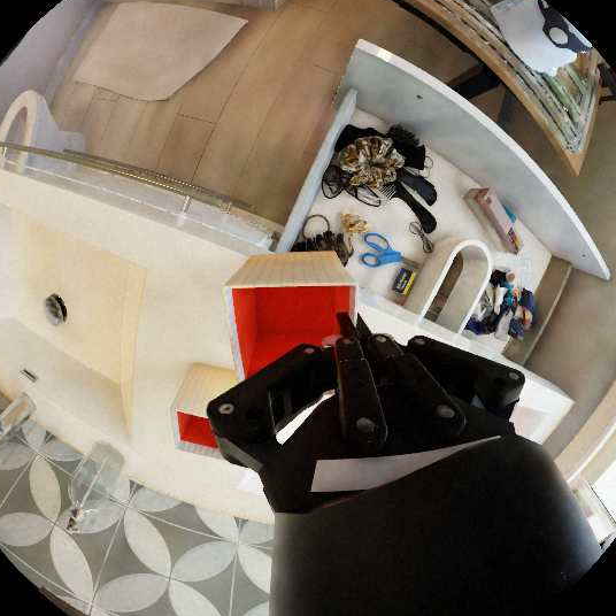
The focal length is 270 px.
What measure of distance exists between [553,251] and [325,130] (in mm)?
931

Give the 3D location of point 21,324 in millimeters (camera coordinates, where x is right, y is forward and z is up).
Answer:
(-683, 374, -42)

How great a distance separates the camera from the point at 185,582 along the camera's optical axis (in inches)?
9.71

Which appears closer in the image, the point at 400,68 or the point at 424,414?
the point at 424,414

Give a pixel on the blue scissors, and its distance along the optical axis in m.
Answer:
(385,258), 0.503 m

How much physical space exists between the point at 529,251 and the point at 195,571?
1005 millimetres

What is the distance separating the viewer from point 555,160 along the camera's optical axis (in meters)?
0.556

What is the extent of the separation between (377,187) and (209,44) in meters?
1.154

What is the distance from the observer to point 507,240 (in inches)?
17.56

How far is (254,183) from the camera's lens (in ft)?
3.296

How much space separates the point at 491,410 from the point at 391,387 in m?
0.042

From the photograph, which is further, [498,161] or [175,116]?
[175,116]

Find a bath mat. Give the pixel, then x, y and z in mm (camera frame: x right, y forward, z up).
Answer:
(124,64), at (-892, 694, 1192)

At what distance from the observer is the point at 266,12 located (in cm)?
67.3

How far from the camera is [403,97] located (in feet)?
0.978

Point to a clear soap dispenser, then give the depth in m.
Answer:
[98,491], 0.256 m

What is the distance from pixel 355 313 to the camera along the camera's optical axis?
0.465ft

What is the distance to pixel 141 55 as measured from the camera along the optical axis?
0.690 m

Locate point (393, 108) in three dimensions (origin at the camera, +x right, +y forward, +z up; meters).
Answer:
(0.146, 0.348, 0.334)

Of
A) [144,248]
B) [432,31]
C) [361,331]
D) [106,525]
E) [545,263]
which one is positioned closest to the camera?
[361,331]

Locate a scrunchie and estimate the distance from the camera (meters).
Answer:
(359, 156), 0.378 meters
